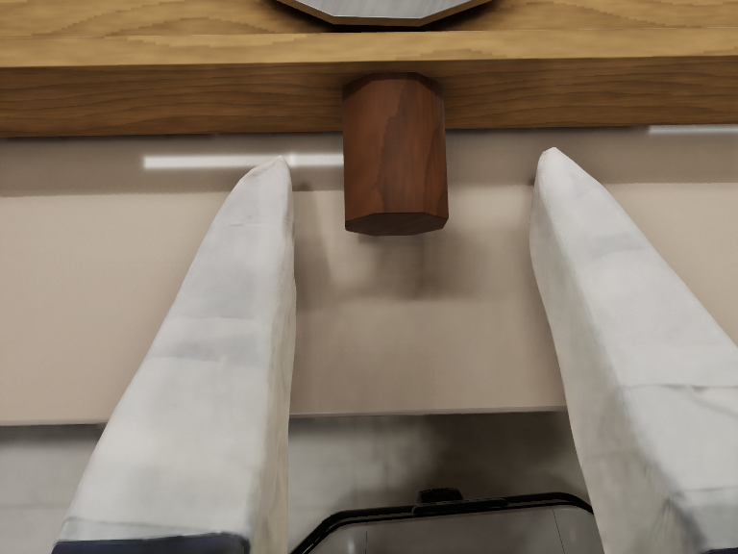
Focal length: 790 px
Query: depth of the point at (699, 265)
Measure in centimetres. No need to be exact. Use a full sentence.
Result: From where the picture was taken, the point at (699, 265) is about 15cm away.
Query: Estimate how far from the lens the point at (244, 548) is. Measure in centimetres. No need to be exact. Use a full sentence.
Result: By my estimate, the point at (244, 548) is 7cm from the camera.
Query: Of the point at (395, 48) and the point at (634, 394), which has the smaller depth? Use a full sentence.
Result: Of the two, the point at (395, 48) and the point at (634, 394), the one nearest the camera is the point at (634, 394).
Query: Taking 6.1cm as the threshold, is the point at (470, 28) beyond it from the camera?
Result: yes
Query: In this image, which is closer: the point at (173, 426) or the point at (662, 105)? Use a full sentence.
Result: Looking at the point at (173, 426) and the point at (662, 105), what sits nearer the lens is the point at (173, 426).
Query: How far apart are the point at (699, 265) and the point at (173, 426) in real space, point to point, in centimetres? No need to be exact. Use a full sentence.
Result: The 3D distance between the point at (699, 265) and the point at (173, 426) comes to 11cm.
